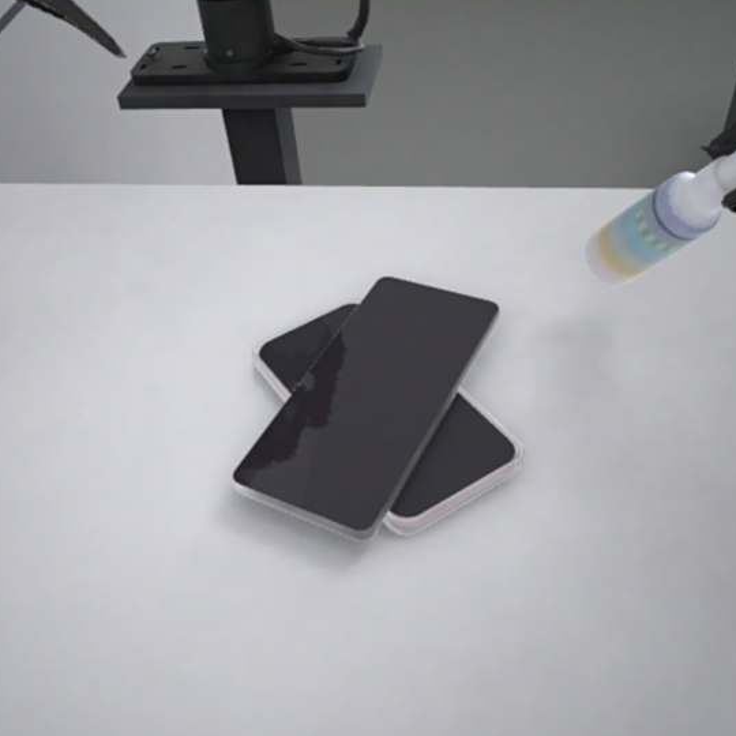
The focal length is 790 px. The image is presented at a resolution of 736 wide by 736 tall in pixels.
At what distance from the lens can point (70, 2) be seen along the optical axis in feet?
1.251

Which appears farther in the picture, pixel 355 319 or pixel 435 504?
pixel 355 319

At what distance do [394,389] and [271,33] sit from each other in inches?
15.75

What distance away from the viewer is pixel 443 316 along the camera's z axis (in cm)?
44.0

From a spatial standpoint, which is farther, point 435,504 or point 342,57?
point 342,57

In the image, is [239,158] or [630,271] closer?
[630,271]

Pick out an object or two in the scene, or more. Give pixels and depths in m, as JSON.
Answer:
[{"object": "small bottle", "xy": [672, 224], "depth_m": 0.372}, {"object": "black phone", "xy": [390, 345], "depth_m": 0.426}, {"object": "clear phone case", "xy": [457, 503], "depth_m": 0.365}]

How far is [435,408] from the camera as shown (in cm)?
39.2

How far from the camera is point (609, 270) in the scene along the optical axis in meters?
0.420

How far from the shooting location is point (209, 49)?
693 mm

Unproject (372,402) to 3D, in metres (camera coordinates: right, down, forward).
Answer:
(0.002, 0.018, 0.397)

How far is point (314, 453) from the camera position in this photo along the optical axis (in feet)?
1.234

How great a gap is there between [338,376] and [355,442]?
46 mm

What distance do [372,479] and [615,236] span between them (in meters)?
0.173

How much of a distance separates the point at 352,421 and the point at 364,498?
0.047 metres

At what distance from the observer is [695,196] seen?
0.362 metres

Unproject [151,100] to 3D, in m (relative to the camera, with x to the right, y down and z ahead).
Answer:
(-0.190, -0.235, 0.699)

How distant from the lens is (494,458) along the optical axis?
14.88 inches
